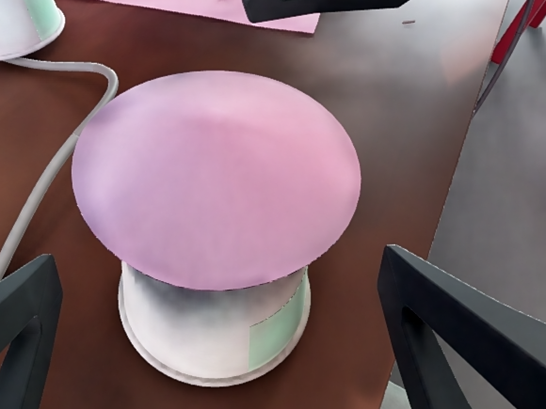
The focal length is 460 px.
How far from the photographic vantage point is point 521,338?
7.5cm

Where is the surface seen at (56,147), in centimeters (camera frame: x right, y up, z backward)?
(-10.6, 2.8, -21.0)

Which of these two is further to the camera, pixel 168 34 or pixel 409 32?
pixel 409 32

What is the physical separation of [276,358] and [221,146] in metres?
0.085

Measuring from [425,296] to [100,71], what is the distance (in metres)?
0.193

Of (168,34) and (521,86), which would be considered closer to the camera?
(168,34)

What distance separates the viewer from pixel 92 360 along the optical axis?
6.07 inches

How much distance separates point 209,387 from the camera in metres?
0.154

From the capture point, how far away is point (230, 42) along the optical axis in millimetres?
276

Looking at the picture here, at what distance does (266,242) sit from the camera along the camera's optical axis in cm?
10.0

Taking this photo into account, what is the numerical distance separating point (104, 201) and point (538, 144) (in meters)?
1.478

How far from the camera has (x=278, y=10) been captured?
0.205 m

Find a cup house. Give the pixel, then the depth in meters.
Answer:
[237, 208], 0.101 meters

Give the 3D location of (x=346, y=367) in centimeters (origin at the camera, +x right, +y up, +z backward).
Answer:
(2.4, -5.4, -16.4)

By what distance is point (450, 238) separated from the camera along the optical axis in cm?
113.3

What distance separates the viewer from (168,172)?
0.338 feet

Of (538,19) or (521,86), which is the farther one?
(538,19)

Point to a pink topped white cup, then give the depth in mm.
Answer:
(24, 16), 230 mm

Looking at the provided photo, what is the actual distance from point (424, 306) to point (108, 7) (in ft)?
0.930
